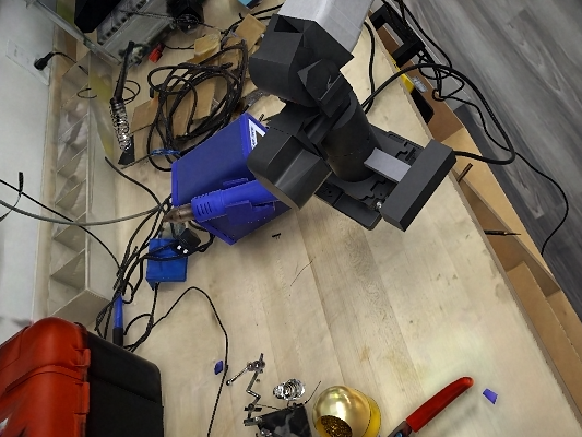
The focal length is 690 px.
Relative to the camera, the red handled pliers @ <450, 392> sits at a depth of 73.9cm.
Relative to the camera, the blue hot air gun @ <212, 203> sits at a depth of 95.5cm.
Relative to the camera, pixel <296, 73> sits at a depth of 58.9cm.
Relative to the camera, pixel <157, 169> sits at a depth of 136.4cm.
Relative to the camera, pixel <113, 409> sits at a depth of 93.4cm.
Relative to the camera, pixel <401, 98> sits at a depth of 102.3cm.
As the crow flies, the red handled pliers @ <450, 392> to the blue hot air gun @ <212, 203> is 41.0cm.
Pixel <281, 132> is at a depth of 63.8cm.
